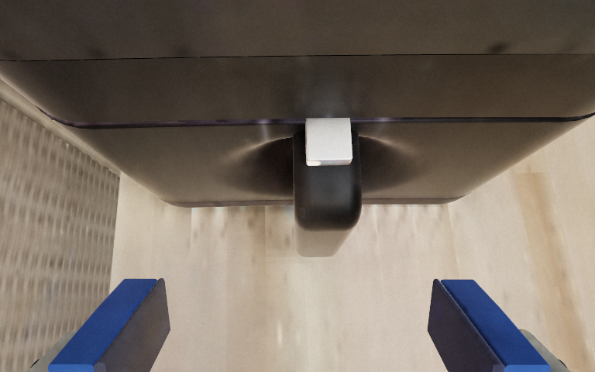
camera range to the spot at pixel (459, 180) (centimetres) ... 24
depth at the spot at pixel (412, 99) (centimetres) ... 15
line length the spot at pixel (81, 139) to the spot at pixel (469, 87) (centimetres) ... 18
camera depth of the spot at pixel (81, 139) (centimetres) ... 18
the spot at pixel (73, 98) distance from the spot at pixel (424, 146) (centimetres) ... 17
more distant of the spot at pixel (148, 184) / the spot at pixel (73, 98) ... spot at pixel (148, 184)
